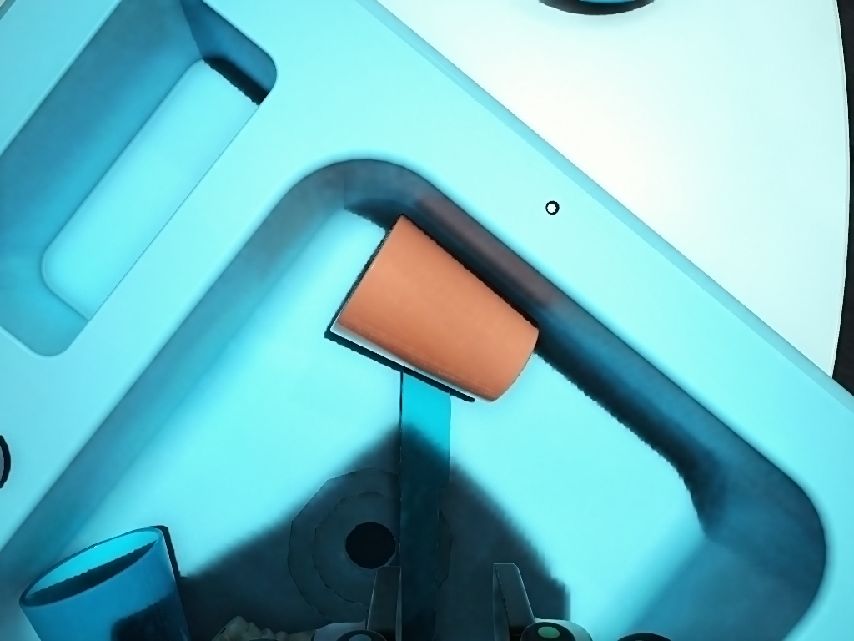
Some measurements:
The side offset from the fingertips to the surface at <764, 134> works out to 127 mm right.
The planar move that aligns the end effector with the surface at <670, 613> is 70 mm right and 13 mm down.
In this camera frame, the fingers aim at the surface at <764, 134> once they move up.
